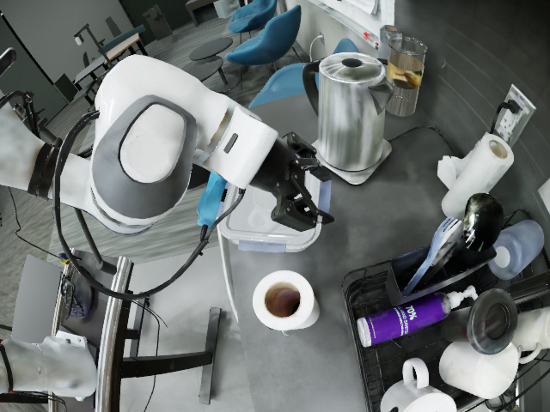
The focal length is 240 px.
### Find the distance between pixel (344, 323) and the camera. Tell me briefly.
I'd estimate 15.2 inches.

### Find out if the purple bottle at (402, 315) is farther than 26 inches from the camera
Answer yes or no.
No

### Where along the depth axis is the silver electric kettle at (348, 83), counting from the camera? Tell me briefly.
That's 13.2 inches.

